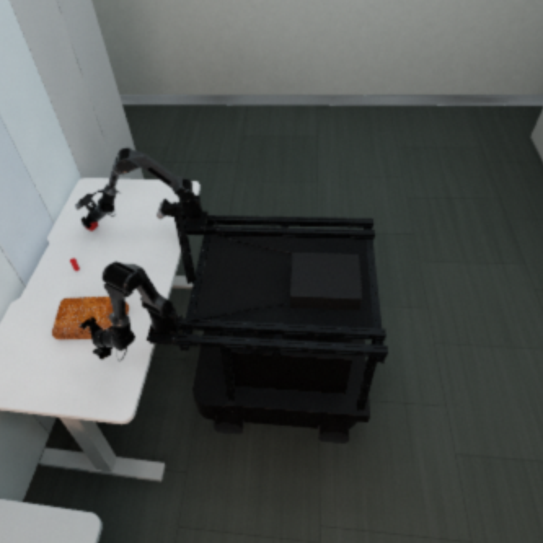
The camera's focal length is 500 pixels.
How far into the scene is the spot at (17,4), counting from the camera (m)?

2.01

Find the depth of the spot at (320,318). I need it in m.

1.88

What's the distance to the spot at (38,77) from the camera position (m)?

2.18

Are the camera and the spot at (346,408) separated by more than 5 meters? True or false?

false

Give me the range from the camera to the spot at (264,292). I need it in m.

1.97

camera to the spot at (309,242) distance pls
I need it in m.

2.16

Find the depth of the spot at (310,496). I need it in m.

2.19

